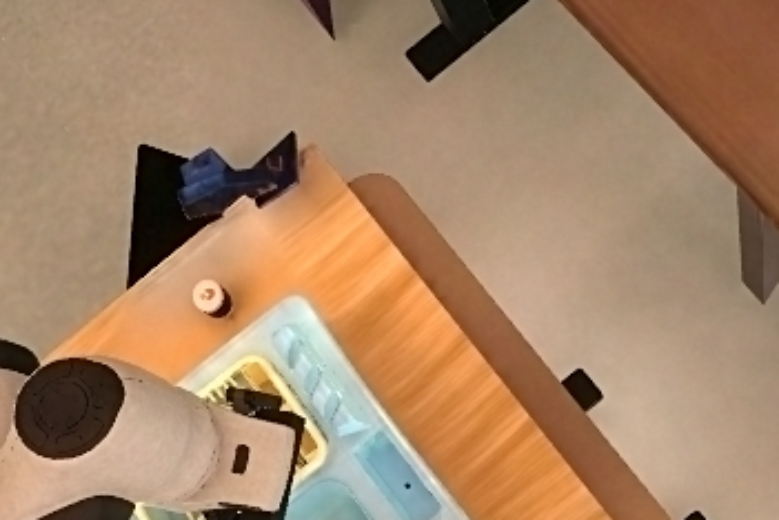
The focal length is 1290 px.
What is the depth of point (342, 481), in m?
1.172
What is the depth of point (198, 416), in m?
0.922
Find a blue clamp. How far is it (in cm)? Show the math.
Location: (274, 174)
Endpoints: (177, 192), (297, 169)
Size in pixels = sqrt((297 - 177)^2 + (192 - 169)^2) = 122 px
True size: about 12.7 cm
Depth = focal length * true size / size in pixels = 1290 * 12.7 / 122 = 134.3 cm
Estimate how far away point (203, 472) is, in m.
0.924
